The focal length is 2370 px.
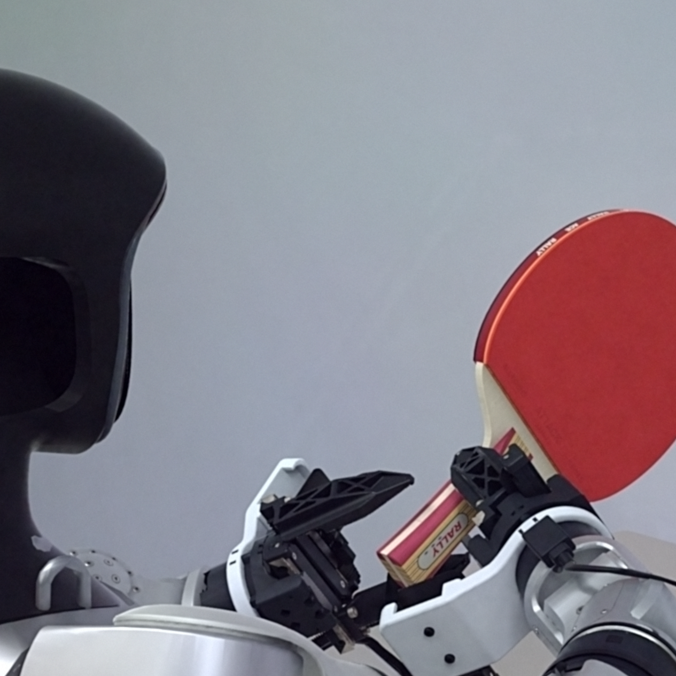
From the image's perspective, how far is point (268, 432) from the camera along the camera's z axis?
2512mm

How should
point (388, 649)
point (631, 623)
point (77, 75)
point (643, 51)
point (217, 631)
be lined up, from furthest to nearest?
point (77, 75), point (643, 51), point (388, 649), point (631, 623), point (217, 631)

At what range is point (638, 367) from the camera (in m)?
1.31

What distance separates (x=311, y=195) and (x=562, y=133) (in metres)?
0.37

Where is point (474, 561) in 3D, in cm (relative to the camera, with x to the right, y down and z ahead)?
(13.1, 21.5, 228.0)

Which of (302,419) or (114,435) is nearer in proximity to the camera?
(302,419)

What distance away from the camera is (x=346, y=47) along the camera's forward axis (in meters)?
2.35

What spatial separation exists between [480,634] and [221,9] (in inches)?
56.34

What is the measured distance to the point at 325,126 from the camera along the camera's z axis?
238.7cm

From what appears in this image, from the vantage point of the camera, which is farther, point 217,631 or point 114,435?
point 114,435

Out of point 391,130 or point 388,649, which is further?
point 391,130

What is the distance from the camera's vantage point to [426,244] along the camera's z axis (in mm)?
2287

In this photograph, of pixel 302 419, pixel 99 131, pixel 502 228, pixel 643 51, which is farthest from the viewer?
pixel 302 419

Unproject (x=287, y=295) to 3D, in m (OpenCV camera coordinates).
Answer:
(-0.053, -0.044, 2.463)

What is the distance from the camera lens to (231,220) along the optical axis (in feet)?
8.28

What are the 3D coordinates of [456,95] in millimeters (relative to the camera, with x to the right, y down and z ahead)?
(111, -228, 2233)

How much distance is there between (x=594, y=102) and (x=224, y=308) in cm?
60.0

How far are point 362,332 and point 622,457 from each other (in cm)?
107.5

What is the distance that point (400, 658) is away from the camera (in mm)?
1186

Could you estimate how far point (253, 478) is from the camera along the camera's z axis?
2.54 metres

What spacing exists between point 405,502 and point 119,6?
681mm

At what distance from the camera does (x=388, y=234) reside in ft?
7.64

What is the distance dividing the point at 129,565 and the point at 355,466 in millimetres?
447
